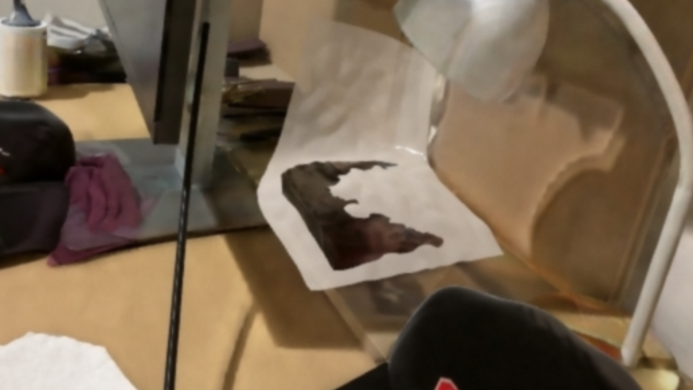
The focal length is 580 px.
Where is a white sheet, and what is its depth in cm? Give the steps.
Location: (353, 144)
Endpoints: (257, 189), (428, 126)
Size in pixels = √((428 − 257)² + (189 − 126)²) = 182 px
Physical size ≈ 23.8 cm
Distance = focal length × physical size ÷ size in pixels = 580 × 23.8 ÷ 182 = 75.8 cm
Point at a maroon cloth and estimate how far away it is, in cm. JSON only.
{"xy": [87, 175], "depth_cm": 61.2}
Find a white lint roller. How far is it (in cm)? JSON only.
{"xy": [24, 36], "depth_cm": 82.1}
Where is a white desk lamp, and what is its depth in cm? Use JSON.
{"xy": [494, 38], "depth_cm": 40.7}
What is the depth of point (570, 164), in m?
0.57
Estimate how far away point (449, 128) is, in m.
0.73
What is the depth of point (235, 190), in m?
0.69
